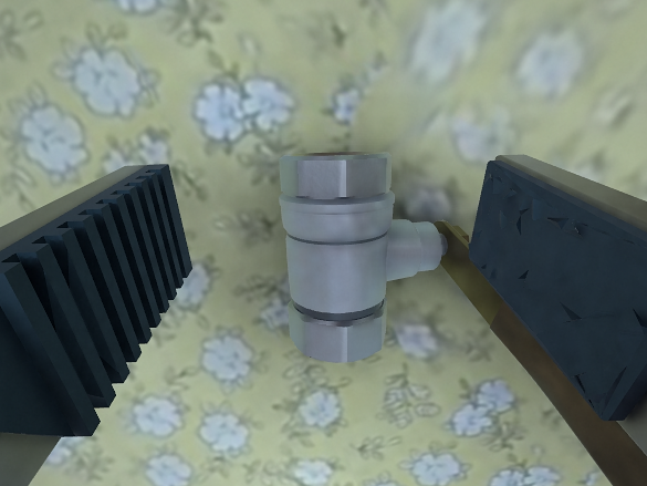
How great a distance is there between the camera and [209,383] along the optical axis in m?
0.161

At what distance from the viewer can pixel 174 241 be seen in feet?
0.228

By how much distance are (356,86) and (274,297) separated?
92mm

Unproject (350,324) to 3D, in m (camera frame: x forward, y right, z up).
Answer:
(0.112, 0.009, -0.027)

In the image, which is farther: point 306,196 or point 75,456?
point 75,456

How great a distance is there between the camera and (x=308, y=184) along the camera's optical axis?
10.1 cm

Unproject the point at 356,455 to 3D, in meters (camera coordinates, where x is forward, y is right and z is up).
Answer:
(0.175, 0.017, -0.110)

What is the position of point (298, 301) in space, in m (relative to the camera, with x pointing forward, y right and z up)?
(0.118, -0.009, -0.020)

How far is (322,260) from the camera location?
106 mm

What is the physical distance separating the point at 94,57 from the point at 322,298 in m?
0.119

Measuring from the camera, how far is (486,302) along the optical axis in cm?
11.2

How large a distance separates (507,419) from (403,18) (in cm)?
18.7

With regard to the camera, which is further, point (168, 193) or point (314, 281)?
point (314, 281)

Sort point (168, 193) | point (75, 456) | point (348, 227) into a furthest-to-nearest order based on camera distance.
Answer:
point (75, 456)
point (348, 227)
point (168, 193)

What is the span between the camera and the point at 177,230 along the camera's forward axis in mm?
69

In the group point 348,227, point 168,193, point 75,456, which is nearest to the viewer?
point 168,193

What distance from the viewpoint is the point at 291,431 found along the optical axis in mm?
170

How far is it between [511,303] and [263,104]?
10.8 centimetres

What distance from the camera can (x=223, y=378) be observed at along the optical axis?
16.0 centimetres

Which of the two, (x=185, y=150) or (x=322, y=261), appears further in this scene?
(x=185, y=150)

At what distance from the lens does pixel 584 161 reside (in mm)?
137

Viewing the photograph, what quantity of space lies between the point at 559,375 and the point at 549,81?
10.6 cm

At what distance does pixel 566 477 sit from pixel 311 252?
19.8 cm
